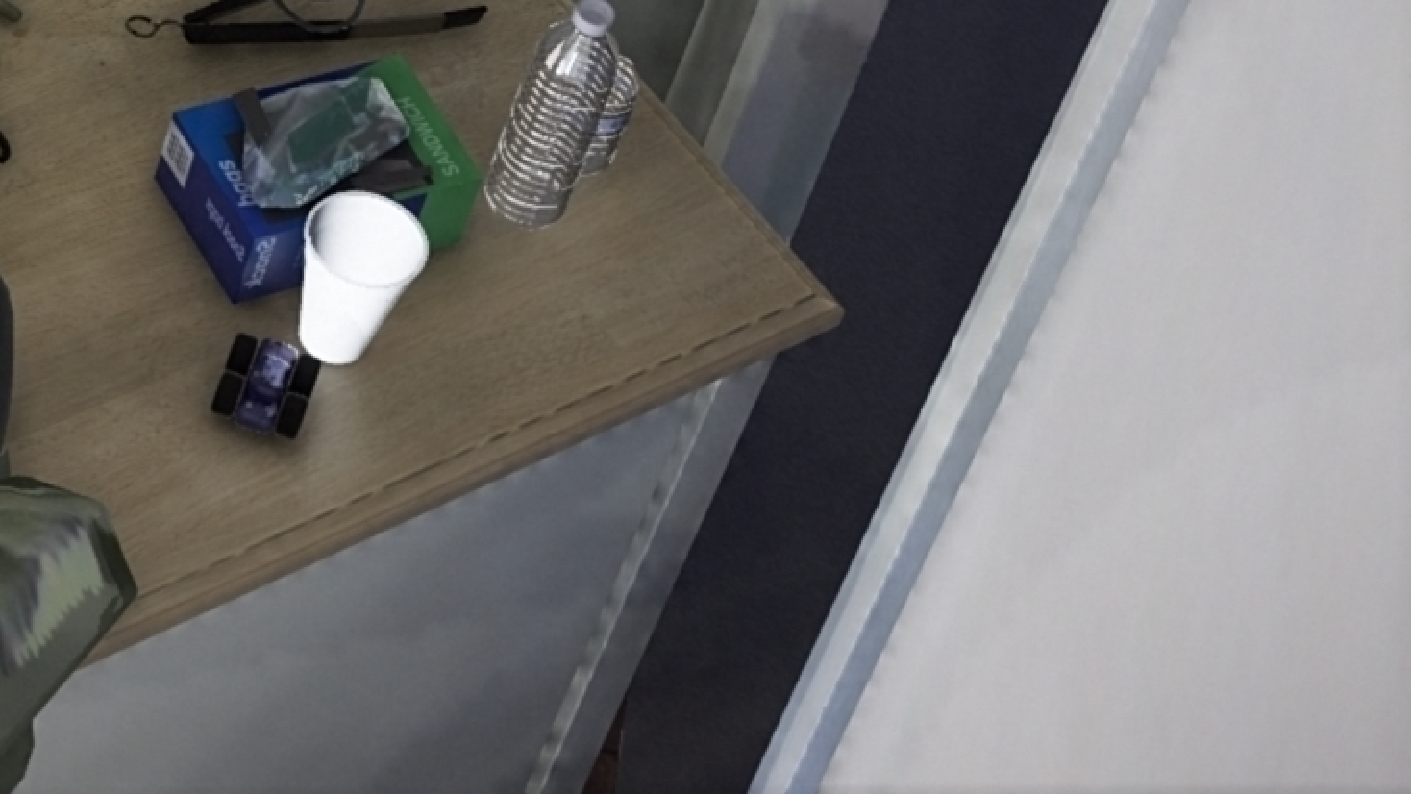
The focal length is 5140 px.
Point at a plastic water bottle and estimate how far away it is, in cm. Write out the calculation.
Location: (543, 147)
Edges: (511, 110), (591, 141)
Apparent size = √((591 - 511)² + (141 - 110)²) = 86 px
Real size ≈ 6.2 cm
Distance = focal length × real size / apparent size = 5140 × 6.2 / 86 = 370.6 cm
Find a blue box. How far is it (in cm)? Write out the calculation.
Location: (366, 116)
Edges: (176, 214), (457, 136)
Apparent size = √((457 - 176)² + (214 - 136)²) = 292 px
Real size ≈ 21.1 cm
Distance = focal length × real size / apparent size = 5140 × 21.1 / 292 = 371.4 cm
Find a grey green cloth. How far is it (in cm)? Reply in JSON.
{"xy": [10, 543], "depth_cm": 328.2}
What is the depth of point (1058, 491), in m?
2.681
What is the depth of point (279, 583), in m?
3.649
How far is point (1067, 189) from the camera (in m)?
2.773
